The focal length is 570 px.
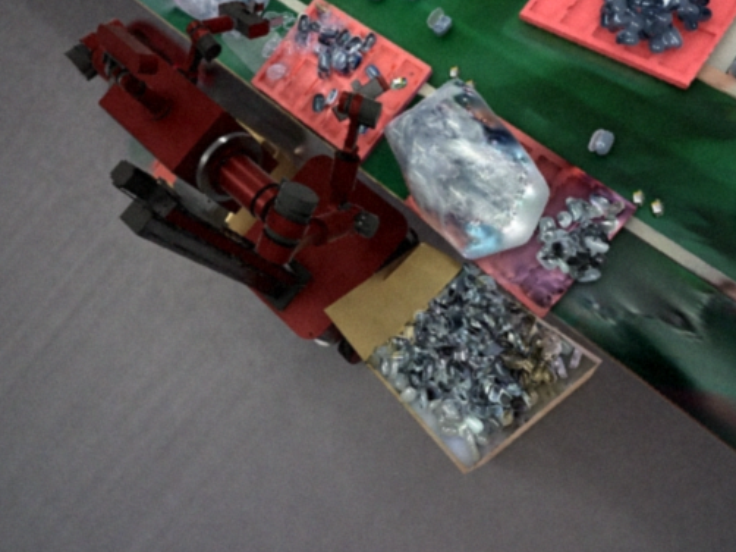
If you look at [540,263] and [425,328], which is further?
[425,328]

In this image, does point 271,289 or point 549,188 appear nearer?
point 549,188

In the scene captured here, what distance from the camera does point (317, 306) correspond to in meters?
2.167

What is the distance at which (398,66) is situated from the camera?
182.2 centimetres

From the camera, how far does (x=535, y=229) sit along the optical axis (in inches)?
62.19

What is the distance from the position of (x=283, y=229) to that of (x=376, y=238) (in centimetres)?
94.3

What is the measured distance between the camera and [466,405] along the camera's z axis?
1752 millimetres

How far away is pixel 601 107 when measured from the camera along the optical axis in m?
1.621

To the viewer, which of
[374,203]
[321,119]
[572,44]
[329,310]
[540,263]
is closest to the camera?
[540,263]

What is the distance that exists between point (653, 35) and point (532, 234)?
627 mm

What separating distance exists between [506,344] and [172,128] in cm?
108.6

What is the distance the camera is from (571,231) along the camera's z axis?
1.488 m

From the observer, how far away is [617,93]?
5.307ft

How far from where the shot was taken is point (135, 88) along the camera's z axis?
4.040ft

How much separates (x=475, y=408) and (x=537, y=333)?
290 mm

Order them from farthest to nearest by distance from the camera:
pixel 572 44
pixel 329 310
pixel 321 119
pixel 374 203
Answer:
pixel 374 203, pixel 329 310, pixel 321 119, pixel 572 44

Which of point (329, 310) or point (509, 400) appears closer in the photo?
point (509, 400)

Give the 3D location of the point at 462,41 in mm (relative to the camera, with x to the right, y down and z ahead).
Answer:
(297, -730, 1810)

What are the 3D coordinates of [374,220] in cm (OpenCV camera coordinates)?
(1.9, -15.2, 160.4)

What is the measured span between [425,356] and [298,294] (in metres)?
0.630

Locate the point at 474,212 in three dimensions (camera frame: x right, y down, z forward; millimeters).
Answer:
(286, -171, 1539)

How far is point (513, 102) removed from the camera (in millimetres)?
1707

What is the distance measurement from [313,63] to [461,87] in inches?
22.35
